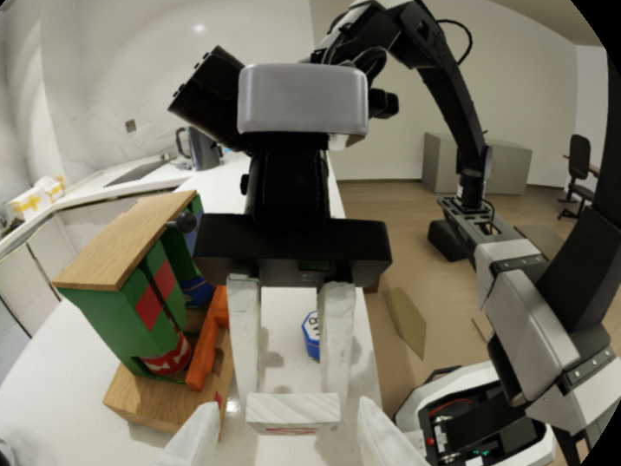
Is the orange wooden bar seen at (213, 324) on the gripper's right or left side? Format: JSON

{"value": "left"}

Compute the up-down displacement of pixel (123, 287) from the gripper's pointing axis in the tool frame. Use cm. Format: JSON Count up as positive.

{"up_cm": 3.6}

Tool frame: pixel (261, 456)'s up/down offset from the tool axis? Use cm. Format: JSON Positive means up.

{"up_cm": -14.3}

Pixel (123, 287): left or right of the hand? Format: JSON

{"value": "left"}

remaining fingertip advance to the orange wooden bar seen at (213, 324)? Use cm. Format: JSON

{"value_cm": 16.5}

